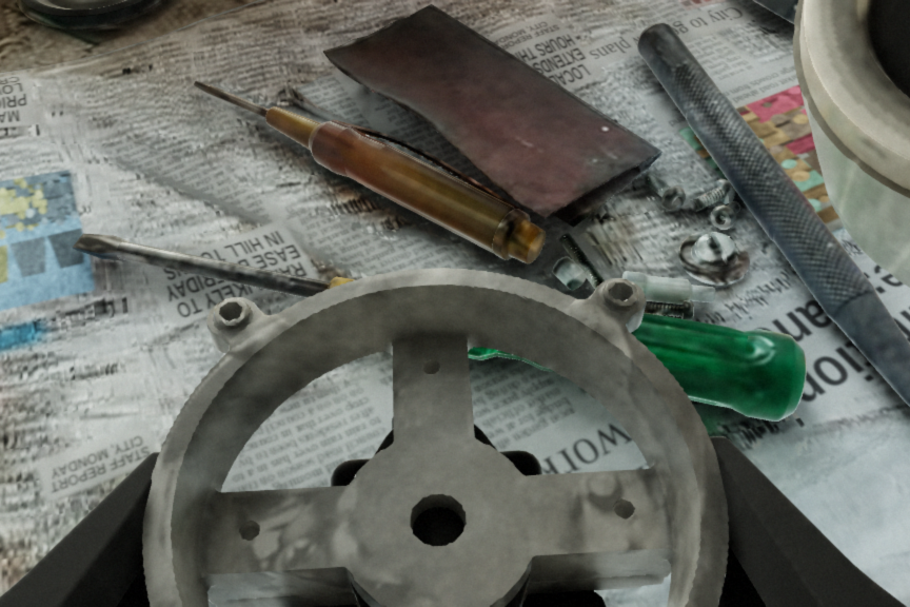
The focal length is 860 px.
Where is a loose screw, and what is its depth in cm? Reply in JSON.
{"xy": [594, 276], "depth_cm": 22.0}
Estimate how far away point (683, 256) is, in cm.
22.8
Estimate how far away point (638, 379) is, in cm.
13.2
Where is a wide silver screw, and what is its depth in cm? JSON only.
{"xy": [728, 257], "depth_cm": 22.3}
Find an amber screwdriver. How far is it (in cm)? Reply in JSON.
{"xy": [327, 147], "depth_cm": 24.2}
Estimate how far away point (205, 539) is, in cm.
12.7
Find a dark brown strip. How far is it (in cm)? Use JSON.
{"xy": [550, 160], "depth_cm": 23.7}
